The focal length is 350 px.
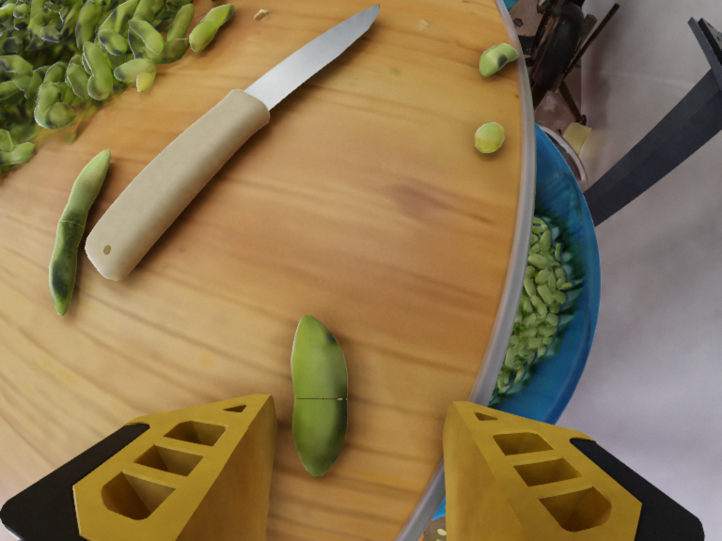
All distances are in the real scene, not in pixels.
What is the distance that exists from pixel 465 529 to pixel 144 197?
0.409 feet

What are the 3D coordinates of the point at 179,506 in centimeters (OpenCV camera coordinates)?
(-2.5, 3.2, 3.6)

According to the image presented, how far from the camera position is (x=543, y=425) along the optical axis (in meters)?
0.07

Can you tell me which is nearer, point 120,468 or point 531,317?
point 120,468

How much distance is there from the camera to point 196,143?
0.10 m

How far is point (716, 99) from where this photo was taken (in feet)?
0.66

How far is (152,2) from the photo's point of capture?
118 mm

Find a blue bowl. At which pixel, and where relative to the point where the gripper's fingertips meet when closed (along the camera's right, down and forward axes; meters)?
(579, 254), offset (0.187, -0.051, 0.173)

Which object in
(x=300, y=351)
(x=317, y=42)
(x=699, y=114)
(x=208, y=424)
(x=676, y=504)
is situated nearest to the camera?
(x=676, y=504)

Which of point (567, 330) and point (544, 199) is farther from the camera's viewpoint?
point (544, 199)

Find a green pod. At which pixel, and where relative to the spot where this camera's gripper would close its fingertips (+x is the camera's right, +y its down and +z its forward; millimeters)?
(86, 197), offset (-103, -64, 14)

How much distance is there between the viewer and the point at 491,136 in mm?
114

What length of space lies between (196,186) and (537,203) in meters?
0.31

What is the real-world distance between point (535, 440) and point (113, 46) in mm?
219

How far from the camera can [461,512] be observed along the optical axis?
0.06 metres

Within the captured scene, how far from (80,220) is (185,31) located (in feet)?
0.37

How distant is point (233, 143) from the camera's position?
0.11 meters

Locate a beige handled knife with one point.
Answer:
(195, 154)

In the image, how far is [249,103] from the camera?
108 mm

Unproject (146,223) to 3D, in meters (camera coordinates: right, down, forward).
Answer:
(-0.067, -0.015, 0.095)
